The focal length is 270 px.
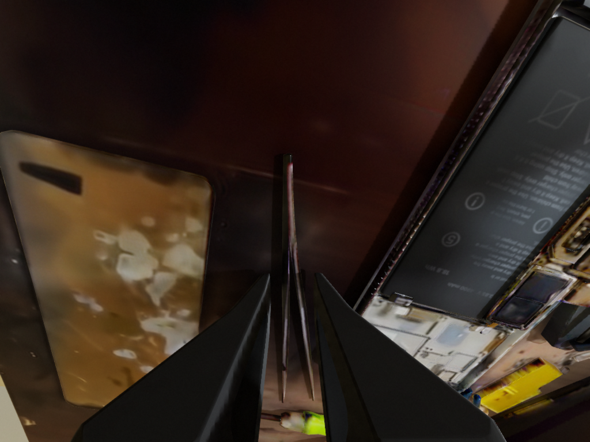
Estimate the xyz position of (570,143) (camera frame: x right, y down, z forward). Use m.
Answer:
(0.085, -0.024, 0.084)

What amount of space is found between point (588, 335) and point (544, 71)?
117mm

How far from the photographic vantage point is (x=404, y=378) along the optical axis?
4.9 centimetres

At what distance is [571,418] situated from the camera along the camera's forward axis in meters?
0.143

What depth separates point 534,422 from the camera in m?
0.152

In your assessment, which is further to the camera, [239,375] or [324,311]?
[324,311]

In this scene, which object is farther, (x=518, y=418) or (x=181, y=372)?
(x=518, y=418)

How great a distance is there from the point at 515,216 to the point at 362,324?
7.2cm

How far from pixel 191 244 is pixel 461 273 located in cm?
10.8

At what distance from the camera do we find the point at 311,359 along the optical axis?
142 millimetres

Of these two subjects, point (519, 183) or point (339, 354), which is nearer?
point (339, 354)

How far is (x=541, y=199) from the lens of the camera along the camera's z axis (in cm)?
9.3

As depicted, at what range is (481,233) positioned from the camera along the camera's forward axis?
0.100 meters

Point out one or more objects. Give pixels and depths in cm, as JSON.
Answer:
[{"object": "metal tweezers", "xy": [287, 210], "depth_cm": 9.9}, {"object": "small yellow rectangle", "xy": [513, 392], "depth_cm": 15.4}, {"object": "neon yellow-green screwdriver", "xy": [316, 423], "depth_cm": 16.3}, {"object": "golden-brown rectangular panel", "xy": [144, 236], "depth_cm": 10.6}]

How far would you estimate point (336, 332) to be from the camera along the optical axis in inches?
2.56

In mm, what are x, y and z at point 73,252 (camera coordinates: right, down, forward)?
(-90, 13, 110)

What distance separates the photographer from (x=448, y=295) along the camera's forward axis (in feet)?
0.374

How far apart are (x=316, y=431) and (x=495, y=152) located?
6.86 inches
